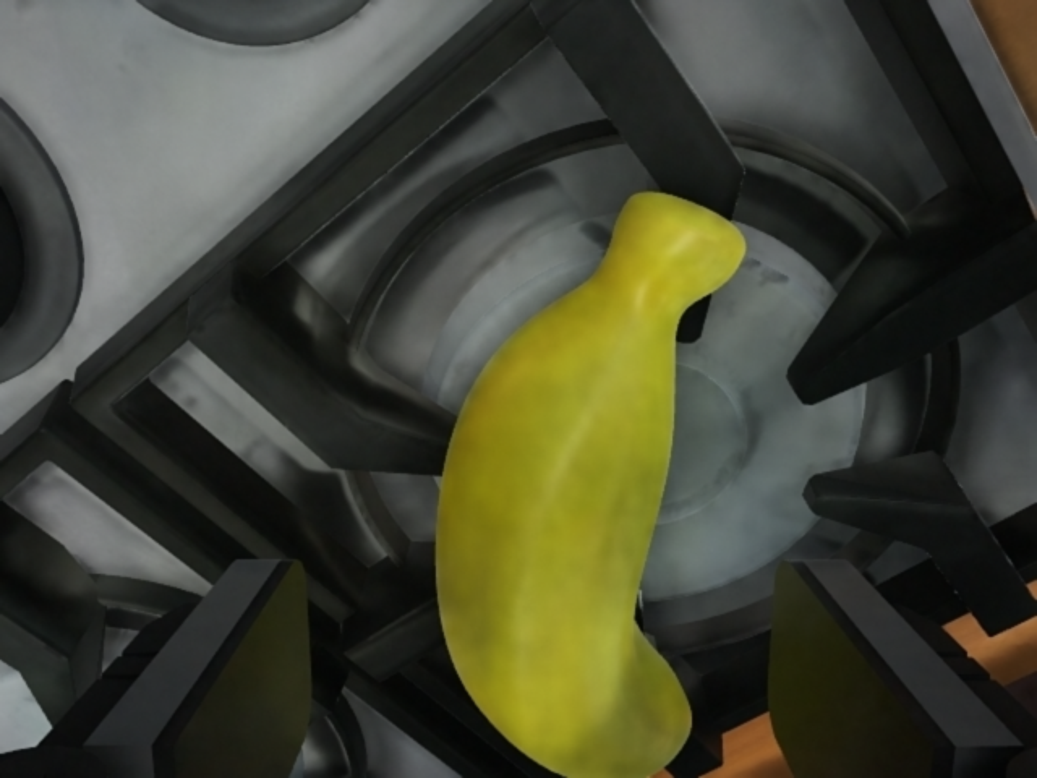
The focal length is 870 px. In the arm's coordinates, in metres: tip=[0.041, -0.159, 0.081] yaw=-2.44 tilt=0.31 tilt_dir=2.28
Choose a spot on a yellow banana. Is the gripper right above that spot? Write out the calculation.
Yellow banana: at (569, 553)
Where the gripper would land: (539, 595)
Offset right in the image ~ 0.004 m
Offset up in the image ~ 0.006 m
Image right, in the arm's axes = (cos(yaw), sin(yaw)) = (cos(-2.44), sin(-2.44)) = (-0.764, -0.645)
Image up, in the arm's axes = (-sin(yaw), cos(yaw)) = (0.645, -0.764)
Move = offset right * image right + offset up * image up = 0.004 * (-0.764, -0.645) + 0.006 * (0.645, -0.764) = (0.001, -0.007) m
Goal = tip + move = (0.041, -0.159) + (0.001, -0.007) = (0.042, -0.166) m
Length of the move = sqrt(0.001**2 + (-0.007)**2) = 0.007 m
Lined up (within 0.02 m)? 0.007 < 0.02, so yes
